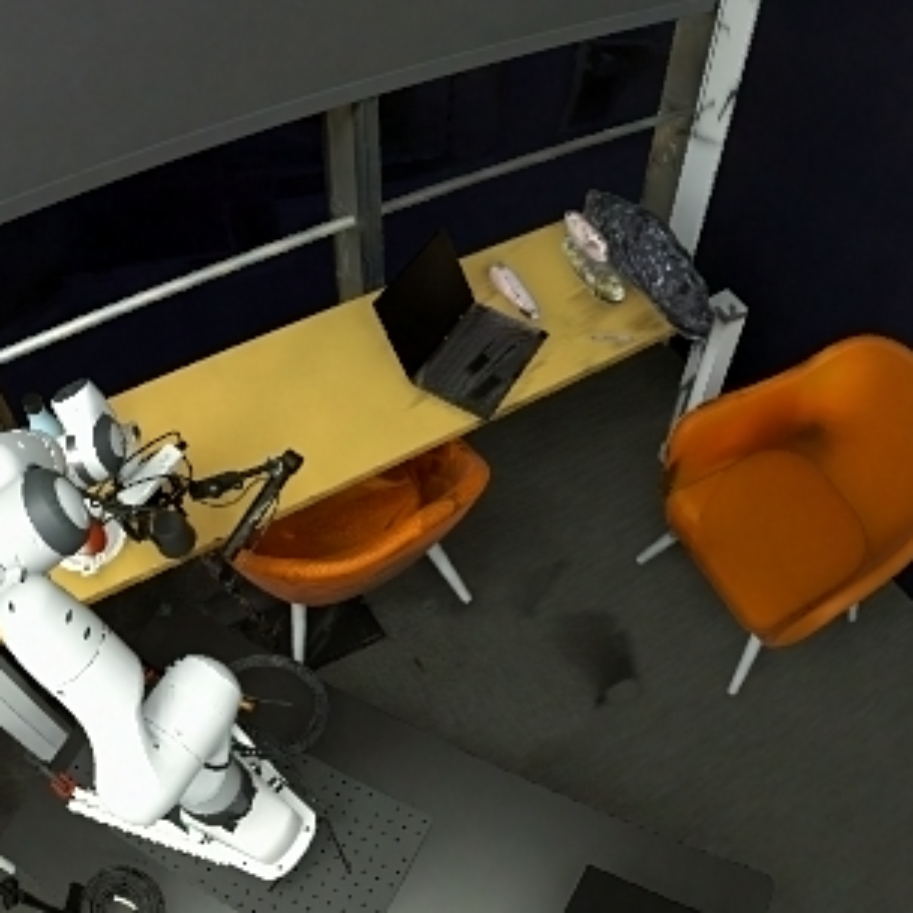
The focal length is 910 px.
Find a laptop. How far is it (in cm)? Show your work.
Pixel: (451, 328)
Endpoints: (397, 273), (510, 389)
Size in pixels = √((510 − 397)² + (389 − 273)²) = 162 px
Physical size ≈ 35.3 cm
Depth = focal length × physical size / size in pixels = 910 × 35.3 / 162 = 198.3 cm
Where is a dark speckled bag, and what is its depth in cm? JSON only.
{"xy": [659, 280], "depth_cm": 210.4}
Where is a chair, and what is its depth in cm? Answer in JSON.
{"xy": [788, 518], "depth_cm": 221.4}
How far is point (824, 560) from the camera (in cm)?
214.2
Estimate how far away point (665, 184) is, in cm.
282.8
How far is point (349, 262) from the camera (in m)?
2.244
